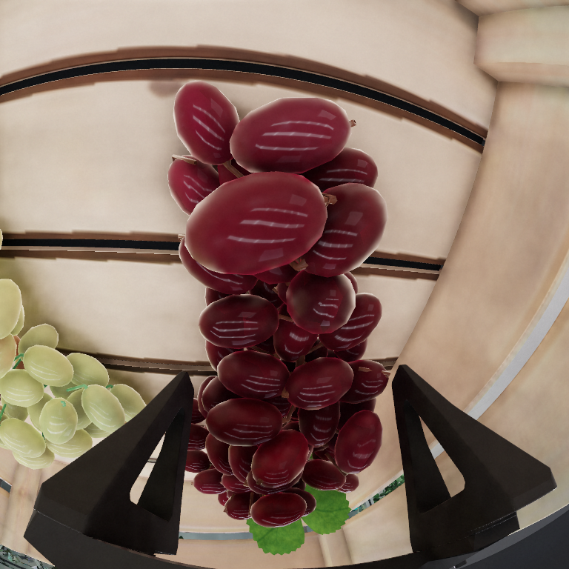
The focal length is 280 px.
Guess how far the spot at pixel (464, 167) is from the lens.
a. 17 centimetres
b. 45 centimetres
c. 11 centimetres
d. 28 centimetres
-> c.
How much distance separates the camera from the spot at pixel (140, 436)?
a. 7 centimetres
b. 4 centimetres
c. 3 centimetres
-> a.
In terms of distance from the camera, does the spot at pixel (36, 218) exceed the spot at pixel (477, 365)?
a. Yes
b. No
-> b.
